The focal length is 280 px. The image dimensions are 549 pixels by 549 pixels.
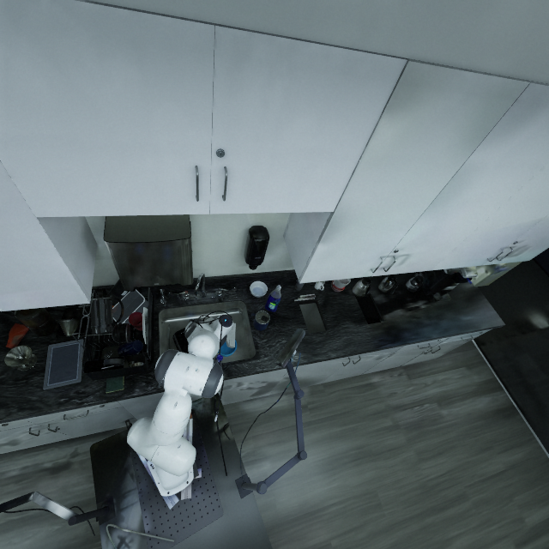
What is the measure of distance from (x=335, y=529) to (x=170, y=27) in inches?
107.34

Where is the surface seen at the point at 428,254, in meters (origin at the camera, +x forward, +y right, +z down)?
(1.547, 0.838, -0.110)

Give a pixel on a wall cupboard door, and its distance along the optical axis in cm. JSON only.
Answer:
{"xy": [378, 193], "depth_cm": 105.4}

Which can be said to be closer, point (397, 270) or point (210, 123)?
point (210, 123)

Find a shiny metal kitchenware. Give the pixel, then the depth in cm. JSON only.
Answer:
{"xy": [25, 360], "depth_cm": 139.6}

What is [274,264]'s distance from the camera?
1869 millimetres

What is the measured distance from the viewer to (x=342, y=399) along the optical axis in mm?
2502

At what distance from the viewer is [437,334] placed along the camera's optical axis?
2.034 m

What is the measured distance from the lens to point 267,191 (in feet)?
3.040

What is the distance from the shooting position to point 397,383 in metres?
2.691

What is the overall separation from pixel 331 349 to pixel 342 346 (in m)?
0.082

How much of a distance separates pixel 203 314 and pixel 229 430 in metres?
0.737

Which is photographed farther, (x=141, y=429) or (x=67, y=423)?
(x=67, y=423)

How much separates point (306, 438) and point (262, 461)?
38.7cm

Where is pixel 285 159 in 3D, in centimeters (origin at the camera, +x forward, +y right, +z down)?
(84.2, 3.2, -34.1)

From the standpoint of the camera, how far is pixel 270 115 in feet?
2.378

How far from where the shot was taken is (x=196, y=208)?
91.2 centimetres

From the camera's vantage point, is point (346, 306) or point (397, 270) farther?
point (346, 306)

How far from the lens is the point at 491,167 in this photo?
3.563 feet
